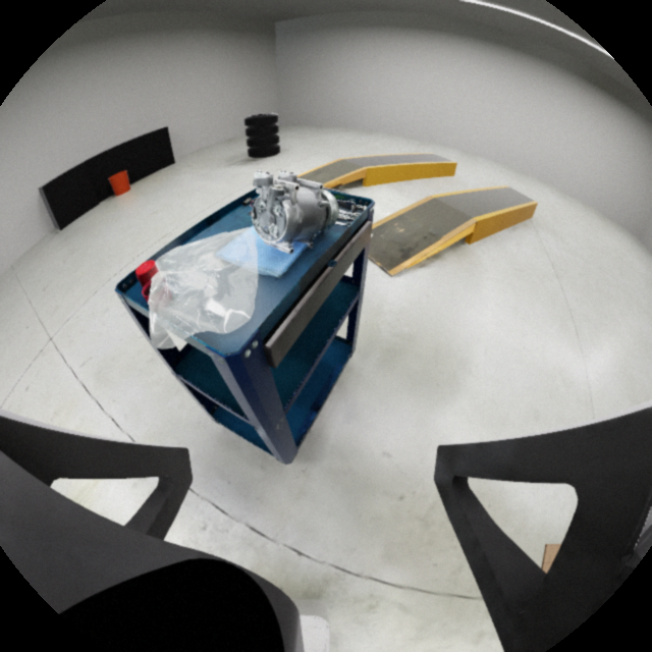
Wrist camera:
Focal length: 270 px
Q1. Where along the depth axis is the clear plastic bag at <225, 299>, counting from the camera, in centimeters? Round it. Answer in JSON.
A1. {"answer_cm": 46}

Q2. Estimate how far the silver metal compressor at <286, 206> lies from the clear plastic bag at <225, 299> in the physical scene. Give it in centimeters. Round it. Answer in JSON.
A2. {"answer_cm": 20}

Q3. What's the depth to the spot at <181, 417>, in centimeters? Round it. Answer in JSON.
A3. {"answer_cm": 109}

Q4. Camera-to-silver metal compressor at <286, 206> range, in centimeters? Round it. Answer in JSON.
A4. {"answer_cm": 46}

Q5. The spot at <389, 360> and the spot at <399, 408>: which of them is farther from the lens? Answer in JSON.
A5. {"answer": "spot at <389, 360>"}

